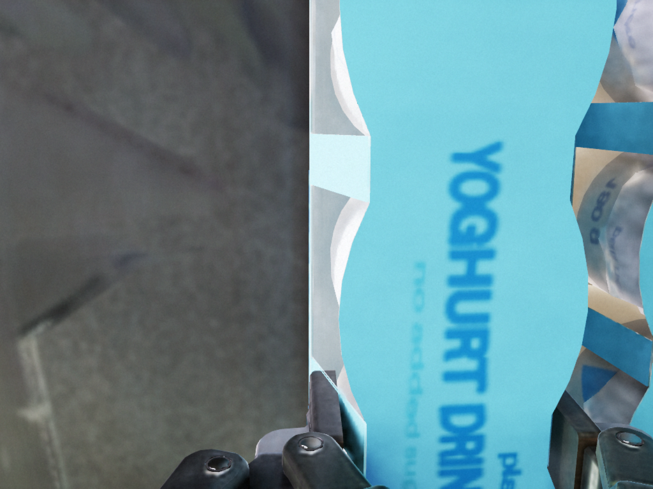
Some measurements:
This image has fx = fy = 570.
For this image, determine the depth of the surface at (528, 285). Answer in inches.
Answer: around 4.9 inches
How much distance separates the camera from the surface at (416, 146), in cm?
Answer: around 11.7 centimetres
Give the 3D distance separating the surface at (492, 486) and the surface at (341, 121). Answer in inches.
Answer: around 5.1 inches
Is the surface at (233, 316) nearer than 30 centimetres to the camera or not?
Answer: yes
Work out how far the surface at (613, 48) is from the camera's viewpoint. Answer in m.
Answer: around 0.165 metres
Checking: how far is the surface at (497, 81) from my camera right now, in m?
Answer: around 0.116 metres
